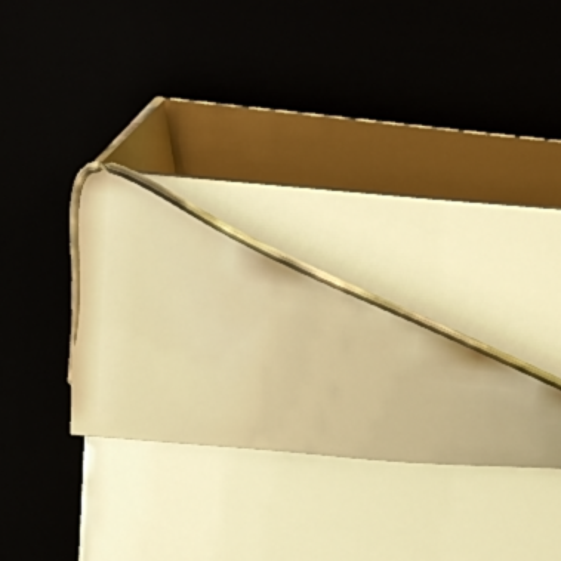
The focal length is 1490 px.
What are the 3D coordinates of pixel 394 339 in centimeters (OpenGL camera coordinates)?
(3.6, -1.9, -46.8)

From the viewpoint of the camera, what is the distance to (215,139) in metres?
0.525

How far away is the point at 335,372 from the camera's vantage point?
18.71 inches

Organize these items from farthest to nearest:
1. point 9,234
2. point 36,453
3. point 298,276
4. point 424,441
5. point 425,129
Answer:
point 36,453 → point 9,234 → point 425,129 → point 424,441 → point 298,276

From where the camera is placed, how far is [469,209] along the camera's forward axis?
0.469 m

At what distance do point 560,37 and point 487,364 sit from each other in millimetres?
141

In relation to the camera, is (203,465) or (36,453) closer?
(203,465)

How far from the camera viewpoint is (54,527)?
0.635m

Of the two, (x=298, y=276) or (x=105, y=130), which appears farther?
(x=105, y=130)

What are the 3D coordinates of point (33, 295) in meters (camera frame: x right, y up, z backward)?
(-0.097, -0.006, -0.580)

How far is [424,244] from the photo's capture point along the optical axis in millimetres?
472

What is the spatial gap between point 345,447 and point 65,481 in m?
0.177

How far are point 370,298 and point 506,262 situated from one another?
48 millimetres

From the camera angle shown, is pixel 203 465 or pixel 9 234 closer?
pixel 203 465

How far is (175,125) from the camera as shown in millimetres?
523

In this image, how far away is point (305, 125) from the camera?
52.4 cm

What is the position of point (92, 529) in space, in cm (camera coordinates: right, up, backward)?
(-6.4, -8.5, -50.2)

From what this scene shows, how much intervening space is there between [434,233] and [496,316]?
3.5 centimetres

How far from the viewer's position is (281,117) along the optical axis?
0.523 m

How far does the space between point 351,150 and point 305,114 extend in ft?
0.068

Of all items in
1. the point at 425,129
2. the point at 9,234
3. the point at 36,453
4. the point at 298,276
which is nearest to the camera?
the point at 298,276

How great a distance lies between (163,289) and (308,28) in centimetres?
12.5

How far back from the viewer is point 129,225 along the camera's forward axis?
0.460m
